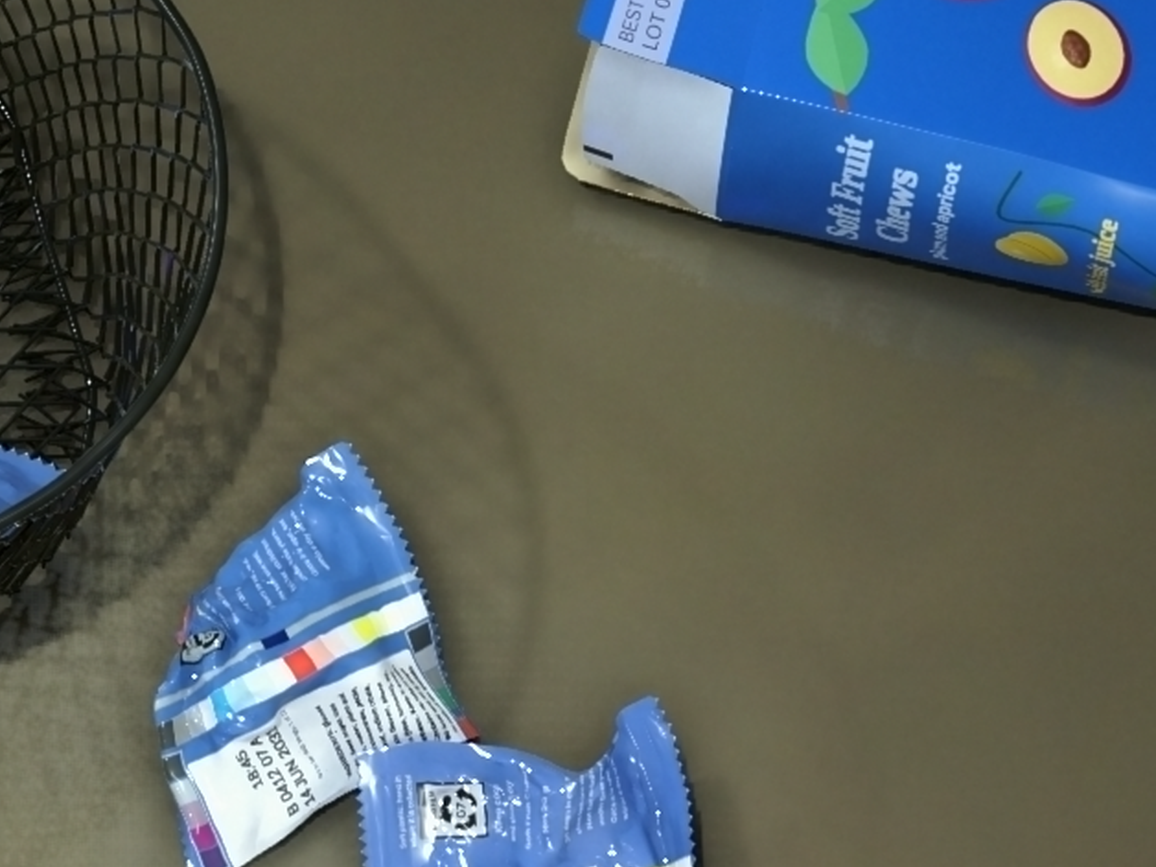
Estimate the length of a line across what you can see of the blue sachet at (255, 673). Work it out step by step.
Actual span ≈ 6.5 cm
Edges: (156, 728), (421, 582)
Span in the image = √((421 - 156)² + (728 - 582)²) = 303 px
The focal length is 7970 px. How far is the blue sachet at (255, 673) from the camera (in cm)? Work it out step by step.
Depth = focal length × actual span / span in the image = 7970 × 6.5 / 303 = 171.0 cm
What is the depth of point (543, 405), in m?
1.727
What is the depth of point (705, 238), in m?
1.740
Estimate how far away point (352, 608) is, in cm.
169.0
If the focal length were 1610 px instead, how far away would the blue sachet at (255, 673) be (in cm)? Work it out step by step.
Depth = focal length × actual span / span in the image = 1610 × 6.5 / 303 = 34.5 cm
